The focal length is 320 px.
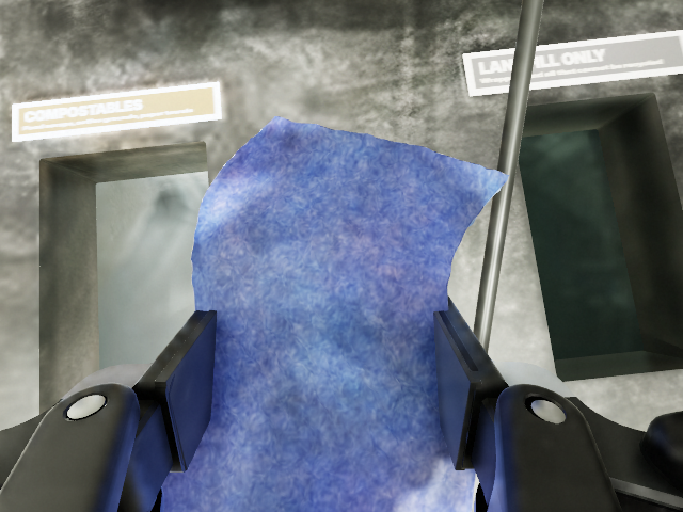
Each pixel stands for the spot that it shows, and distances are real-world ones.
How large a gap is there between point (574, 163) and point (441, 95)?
0.884ft

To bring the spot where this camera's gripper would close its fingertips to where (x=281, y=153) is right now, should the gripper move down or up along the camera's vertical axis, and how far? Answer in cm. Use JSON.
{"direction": "up", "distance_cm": 4.6}

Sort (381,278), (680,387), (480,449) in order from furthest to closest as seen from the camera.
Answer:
(680,387)
(381,278)
(480,449)

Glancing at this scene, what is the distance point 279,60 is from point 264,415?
30.0cm

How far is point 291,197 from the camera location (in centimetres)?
8.1

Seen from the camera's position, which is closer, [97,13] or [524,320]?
[524,320]

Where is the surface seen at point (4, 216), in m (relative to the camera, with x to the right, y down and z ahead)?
(-0.285, -0.034, 0.270)

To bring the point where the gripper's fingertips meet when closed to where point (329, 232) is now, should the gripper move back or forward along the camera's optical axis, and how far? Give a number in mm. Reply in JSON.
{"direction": "back", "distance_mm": 18}

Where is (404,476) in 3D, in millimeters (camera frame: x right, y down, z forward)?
(14, 48, 70)

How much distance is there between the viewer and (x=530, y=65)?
0.488ft

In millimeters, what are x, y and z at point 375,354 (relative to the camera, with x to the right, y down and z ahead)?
(8, 23, 74)

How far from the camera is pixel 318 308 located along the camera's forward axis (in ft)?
0.25

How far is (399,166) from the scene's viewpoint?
3.23 inches

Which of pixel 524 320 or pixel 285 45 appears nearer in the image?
pixel 524 320

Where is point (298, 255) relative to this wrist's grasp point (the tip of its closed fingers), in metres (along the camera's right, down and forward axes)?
(-0.006, -0.019, -0.019)

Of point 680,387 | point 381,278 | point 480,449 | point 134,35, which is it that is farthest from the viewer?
point 134,35

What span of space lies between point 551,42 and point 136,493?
390mm

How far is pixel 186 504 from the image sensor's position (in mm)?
71

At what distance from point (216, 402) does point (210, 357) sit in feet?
0.04

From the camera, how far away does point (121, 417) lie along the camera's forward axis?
0.05 meters

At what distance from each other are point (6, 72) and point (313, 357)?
1.336ft

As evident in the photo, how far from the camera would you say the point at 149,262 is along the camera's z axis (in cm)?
51.6

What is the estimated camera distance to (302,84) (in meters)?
0.28

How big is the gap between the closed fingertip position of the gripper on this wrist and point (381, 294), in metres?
0.03

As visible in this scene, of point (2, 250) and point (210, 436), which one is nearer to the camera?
point (210, 436)

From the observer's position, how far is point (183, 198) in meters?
0.59
